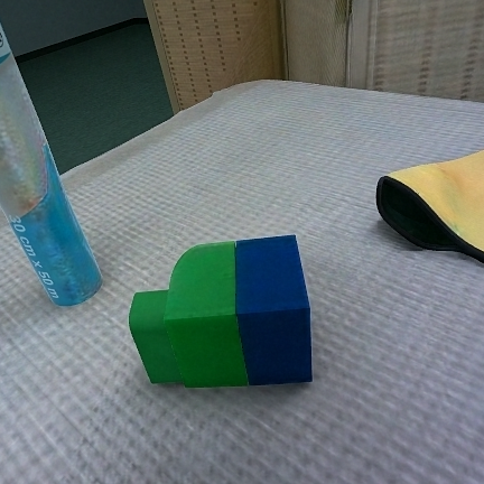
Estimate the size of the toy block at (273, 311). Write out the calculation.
Physical size ≈ 8.7 cm
Edges: (268, 237), (278, 384)
Size in the image = √((278 − 268)² + (384 − 237)²) = 147 px
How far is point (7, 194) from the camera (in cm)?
27.8
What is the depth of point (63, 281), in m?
0.32
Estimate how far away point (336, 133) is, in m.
0.52
